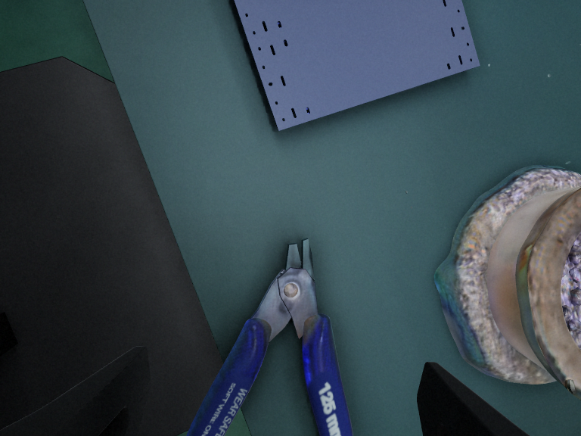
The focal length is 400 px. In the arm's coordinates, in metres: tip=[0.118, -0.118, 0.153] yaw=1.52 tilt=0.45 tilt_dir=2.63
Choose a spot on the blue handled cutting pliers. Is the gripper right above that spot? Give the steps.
Blue handled cutting pliers: at (330, 396)
Going straight down, the gripper lands at: (253, 304)
Error right in the image ≈ 0.034 m
Error up in the image ≈ -0.038 m
Image right, in the arm's axes = (cos(yaw), sin(yaw)) = (cos(1.52), sin(1.52)) = (0.051, 0.999)
Image up, in the arm's axes = (-sin(yaw), cos(yaw)) = (-0.999, 0.051)
Move = error right × image right + error up × image up = 0.034 × (0.051, 0.999) + (-0.038) × (-0.999, 0.051) = (0.040, 0.032) m
Goal = tip + move = (0.118, -0.118) + (0.040, 0.032) = (0.158, -0.086) m
Length of the move = √(0.040² + 0.032²) = 0.051 m
Lined up (within 0.02 m)? 0.051 ≥ 0.02, so no
